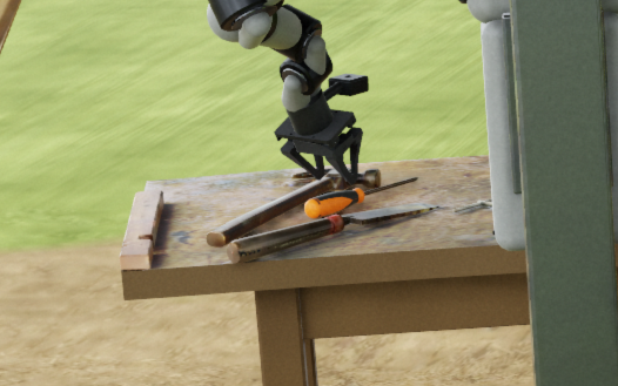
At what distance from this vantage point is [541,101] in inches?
142.95

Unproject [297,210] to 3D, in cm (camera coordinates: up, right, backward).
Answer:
(-2.5, -1.6, -442.7)

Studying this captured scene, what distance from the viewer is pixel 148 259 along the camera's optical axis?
4.188 meters

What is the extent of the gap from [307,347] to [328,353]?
172.8 cm

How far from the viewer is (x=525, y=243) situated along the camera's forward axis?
372.7 centimetres

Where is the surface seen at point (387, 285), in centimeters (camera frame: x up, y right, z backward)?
(-12.6, 10.6, -428.2)

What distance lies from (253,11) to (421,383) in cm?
230.0

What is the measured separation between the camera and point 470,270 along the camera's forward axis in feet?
13.730

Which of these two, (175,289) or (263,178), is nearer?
(175,289)

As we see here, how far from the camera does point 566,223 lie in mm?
3667

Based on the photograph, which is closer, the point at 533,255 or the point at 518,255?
the point at 533,255

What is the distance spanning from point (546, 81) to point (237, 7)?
472 mm

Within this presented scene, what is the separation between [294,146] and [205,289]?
27.9 centimetres

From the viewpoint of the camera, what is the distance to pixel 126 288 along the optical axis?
13.778ft

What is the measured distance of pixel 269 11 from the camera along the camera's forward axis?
12.953 feet

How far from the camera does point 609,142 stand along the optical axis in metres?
3.763

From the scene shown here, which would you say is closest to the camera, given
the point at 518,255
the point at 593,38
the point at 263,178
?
the point at 593,38
